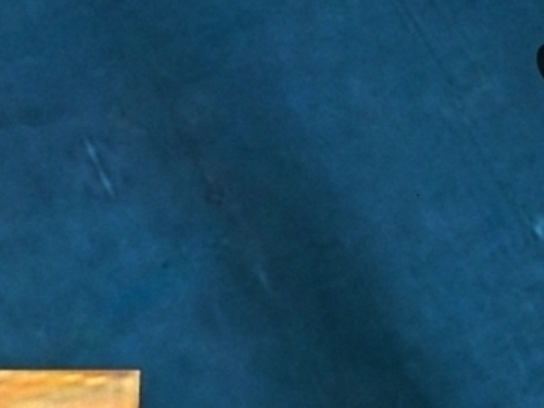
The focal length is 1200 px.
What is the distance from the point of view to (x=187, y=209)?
474 mm

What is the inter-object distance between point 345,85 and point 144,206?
10.3 cm

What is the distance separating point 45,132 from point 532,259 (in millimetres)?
202

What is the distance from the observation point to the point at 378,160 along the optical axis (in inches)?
19.55

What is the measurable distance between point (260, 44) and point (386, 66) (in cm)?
5.4

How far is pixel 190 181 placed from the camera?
18.90 inches

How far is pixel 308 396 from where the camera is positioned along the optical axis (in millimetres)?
447

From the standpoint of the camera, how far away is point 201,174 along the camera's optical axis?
482mm

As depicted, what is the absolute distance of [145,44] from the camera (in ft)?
1.658

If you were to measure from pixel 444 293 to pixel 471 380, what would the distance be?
3.6 cm

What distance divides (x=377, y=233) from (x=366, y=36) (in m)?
0.093

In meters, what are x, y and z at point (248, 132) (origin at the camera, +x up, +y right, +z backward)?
(0.029, -0.010, -0.494)

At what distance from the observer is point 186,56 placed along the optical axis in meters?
0.506

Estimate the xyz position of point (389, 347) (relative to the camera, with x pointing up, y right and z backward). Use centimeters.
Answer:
(-5.5, 4.5, -46.0)

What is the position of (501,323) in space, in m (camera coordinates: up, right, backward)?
(-0.047, 0.090, -0.472)

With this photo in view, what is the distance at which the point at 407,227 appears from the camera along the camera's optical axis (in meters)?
0.485

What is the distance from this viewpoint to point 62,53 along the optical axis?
0.498 meters
